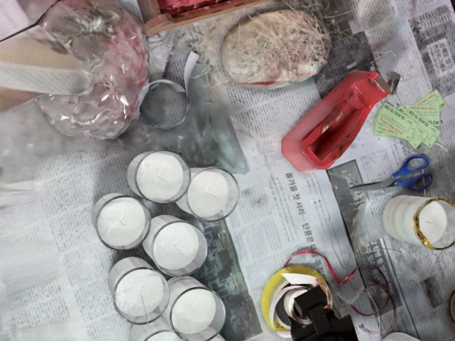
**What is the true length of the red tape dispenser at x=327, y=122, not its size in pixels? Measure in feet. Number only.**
0.7

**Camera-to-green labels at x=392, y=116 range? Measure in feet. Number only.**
4.8

